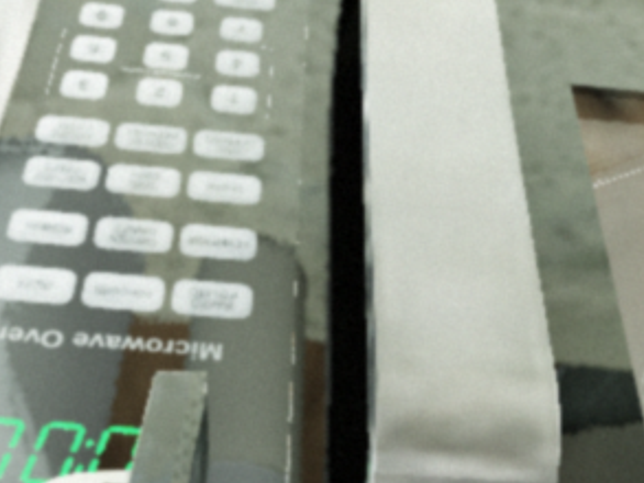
<question>Of the two, point (231, 9) and point (620, 387), which is closest to the camera?
[A] point (231, 9) [B] point (620, 387)</question>
<answer>B</answer>
<question>Is point (128, 411) at less than 300 millimeters from the camera?
[A] Yes [B] No</question>
<answer>A</answer>
<question>Can you see whether point (306, 181) or point (563, 468) is farther from the camera?
[A] point (306, 181) [B] point (563, 468)</question>
<answer>A</answer>
<question>What's farther from the viewpoint: point (543, 36) or point (139, 385)?
[A] point (139, 385) [B] point (543, 36)</question>
<answer>B</answer>
